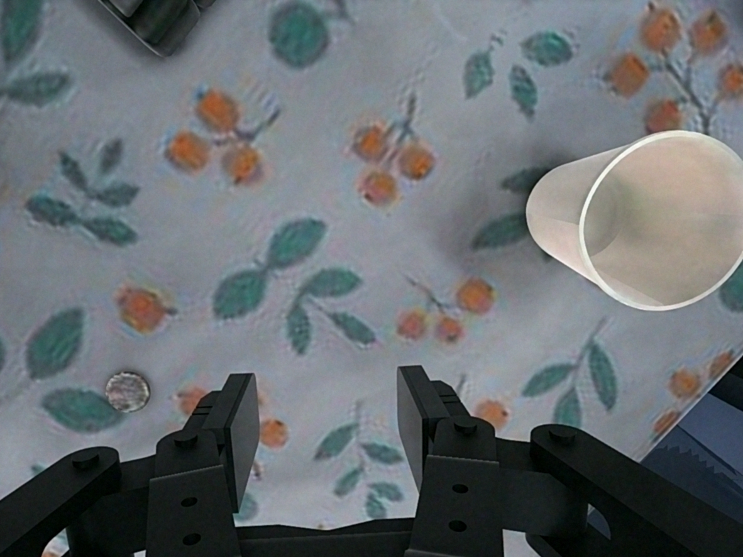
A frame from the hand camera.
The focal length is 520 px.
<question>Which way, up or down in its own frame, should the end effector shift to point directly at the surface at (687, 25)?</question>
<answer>up</answer>
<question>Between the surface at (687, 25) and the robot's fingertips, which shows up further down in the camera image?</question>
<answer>the robot's fingertips</answer>
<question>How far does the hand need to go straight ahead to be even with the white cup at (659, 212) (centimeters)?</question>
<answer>about 12.2 centimeters</answer>
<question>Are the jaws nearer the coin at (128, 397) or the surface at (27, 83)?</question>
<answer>the coin at (128, 397)</answer>
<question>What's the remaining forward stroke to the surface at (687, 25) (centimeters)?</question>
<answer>about 15.4 centimeters</answer>
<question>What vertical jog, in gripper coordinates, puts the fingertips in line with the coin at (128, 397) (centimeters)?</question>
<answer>down: 5.9 centimeters</answer>
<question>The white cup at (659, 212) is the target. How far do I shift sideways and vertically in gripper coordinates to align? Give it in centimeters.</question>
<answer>right: 16.9 centimeters, then up: 4.8 centimeters</answer>
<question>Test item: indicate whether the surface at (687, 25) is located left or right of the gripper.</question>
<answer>right</answer>
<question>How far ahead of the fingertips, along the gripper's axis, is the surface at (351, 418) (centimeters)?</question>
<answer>about 14.9 centimeters</answer>
